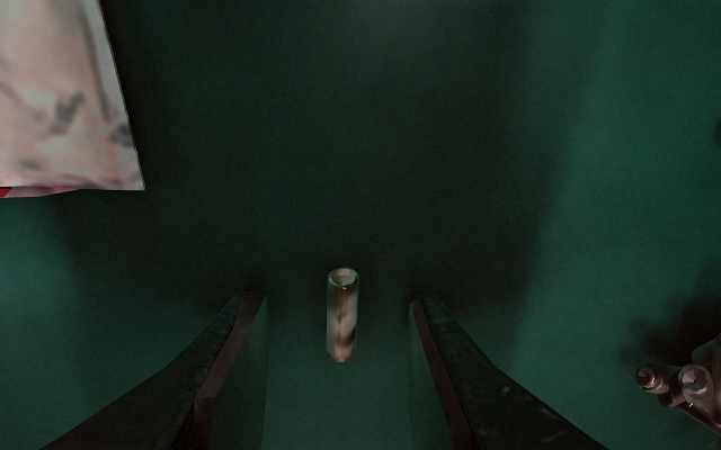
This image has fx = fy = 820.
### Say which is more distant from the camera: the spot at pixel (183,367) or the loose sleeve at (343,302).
From the camera's viewpoint, the farther of the spot at pixel (183,367) and the loose sleeve at (343,302) is the loose sleeve at (343,302).

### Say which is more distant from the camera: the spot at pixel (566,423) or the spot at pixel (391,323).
From the camera's viewpoint, the farther of the spot at pixel (566,423) and the spot at pixel (391,323) is the spot at pixel (391,323).

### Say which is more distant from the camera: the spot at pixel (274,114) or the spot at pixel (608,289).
From the camera's viewpoint, the farther of the spot at pixel (274,114) and the spot at pixel (608,289) is the spot at pixel (608,289).

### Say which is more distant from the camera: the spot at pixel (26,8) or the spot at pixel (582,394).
From the camera's viewpoint, the farther of the spot at pixel (26,8) and the spot at pixel (582,394) is the spot at pixel (582,394).

